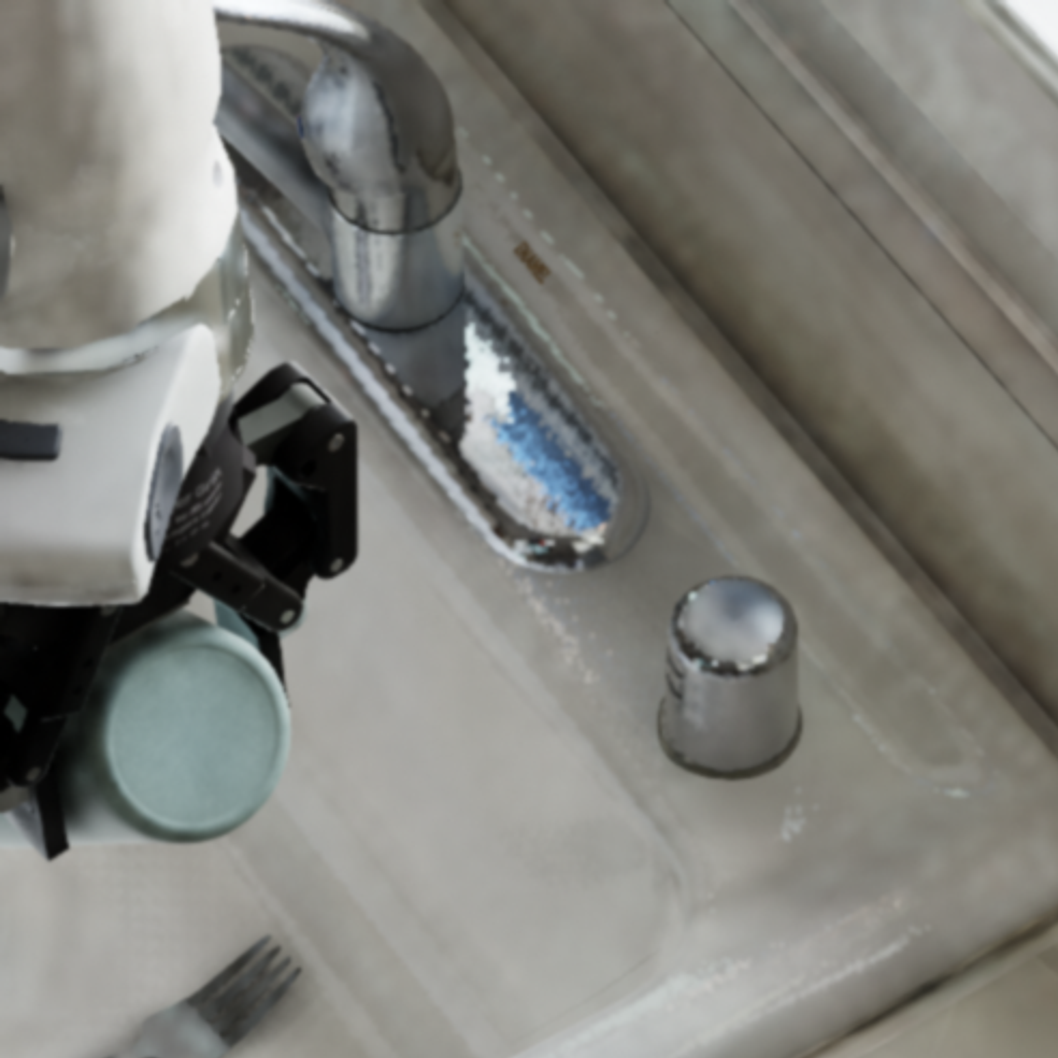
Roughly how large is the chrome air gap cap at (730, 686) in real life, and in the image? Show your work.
Actual span ≈ 6.8 cm
Opposite edges: (730, 574), (730, 780)
Span in pixels = 780 - 574 = 206 px
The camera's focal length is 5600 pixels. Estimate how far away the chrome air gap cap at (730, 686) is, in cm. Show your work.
Depth = focal length · actual span / span in pixels = 5600 · 6.8 / 206 = 184.9 cm
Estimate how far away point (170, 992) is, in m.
1.952
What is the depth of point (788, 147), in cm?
182.3
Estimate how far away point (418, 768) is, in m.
1.906
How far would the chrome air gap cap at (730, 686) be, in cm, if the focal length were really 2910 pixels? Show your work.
Depth = focal length · actual span / span in pixels = 2910 · 6.8 / 206 = 96.1 cm
